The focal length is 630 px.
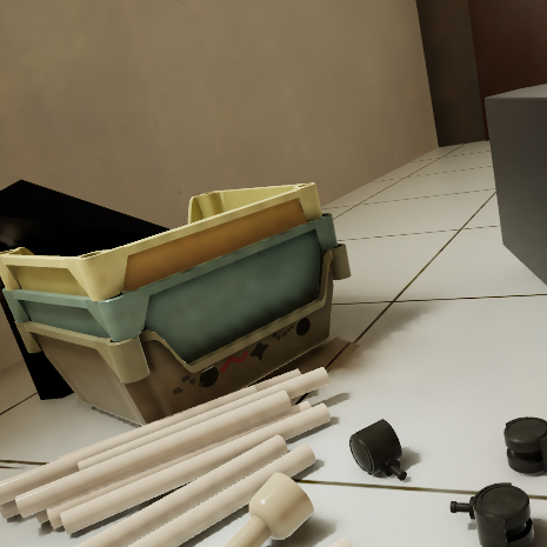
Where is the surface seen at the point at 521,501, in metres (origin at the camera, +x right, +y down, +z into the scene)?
(0.156, 0.145, 0.367)

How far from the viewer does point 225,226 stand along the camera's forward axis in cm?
69.1

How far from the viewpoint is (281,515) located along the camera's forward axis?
432 millimetres

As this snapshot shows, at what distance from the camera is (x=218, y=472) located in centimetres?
53.4

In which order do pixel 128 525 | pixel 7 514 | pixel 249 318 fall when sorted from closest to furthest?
pixel 128 525
pixel 7 514
pixel 249 318

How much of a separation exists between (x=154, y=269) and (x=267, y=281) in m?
0.14

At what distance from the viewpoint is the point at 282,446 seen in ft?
1.83

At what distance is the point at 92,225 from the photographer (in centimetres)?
89.6

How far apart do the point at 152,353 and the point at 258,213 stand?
0.643 feet

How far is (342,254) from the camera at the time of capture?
0.77 m

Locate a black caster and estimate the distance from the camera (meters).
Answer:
[528,458], 0.434 meters

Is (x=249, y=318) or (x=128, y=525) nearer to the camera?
(x=128, y=525)

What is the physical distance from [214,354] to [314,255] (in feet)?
0.61

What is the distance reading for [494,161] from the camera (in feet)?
2.74

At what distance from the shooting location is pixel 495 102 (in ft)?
2.52

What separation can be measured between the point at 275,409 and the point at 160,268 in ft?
0.58

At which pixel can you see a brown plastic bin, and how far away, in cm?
[98, 375], 68.8 cm

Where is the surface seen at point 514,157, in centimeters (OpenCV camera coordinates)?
(28.8, -13.9, 72.0)

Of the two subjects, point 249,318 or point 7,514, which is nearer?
point 7,514
